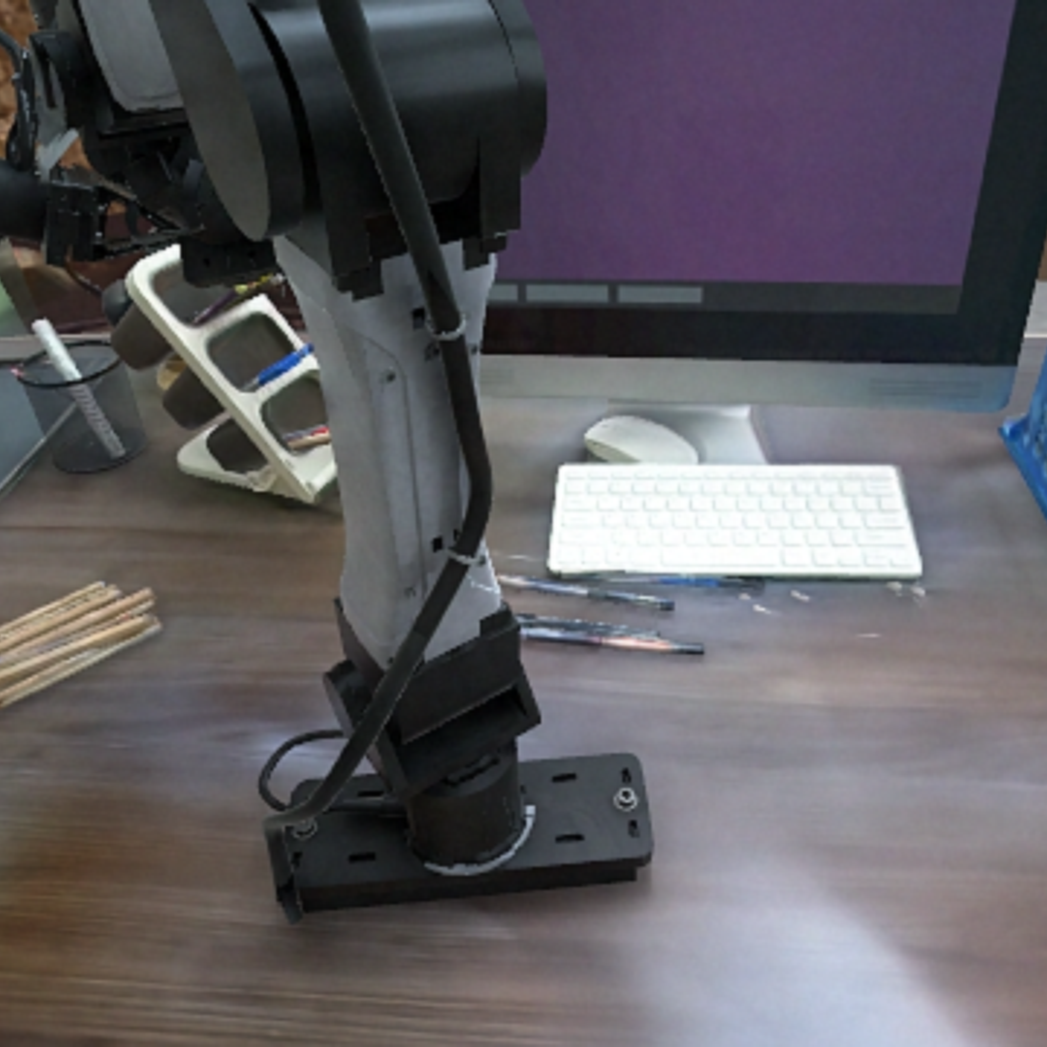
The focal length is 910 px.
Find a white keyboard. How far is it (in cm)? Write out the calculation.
Pixel: (594, 527)
Opposite edges: (552, 522), (912, 522)
Size in pixels = 912 − 552 = 360 px
Real size ≈ 28.9 cm
Distance from the camera = focal length × real size ÷ size in pixels = 910 × 28.9 ÷ 360 = 73.1 cm
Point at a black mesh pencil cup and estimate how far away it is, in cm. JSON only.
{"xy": [91, 414], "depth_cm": 82.0}
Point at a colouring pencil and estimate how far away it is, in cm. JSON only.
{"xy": [45, 676], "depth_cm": 62.5}
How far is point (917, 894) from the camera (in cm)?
48.9
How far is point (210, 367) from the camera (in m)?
0.746
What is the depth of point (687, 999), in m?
0.448
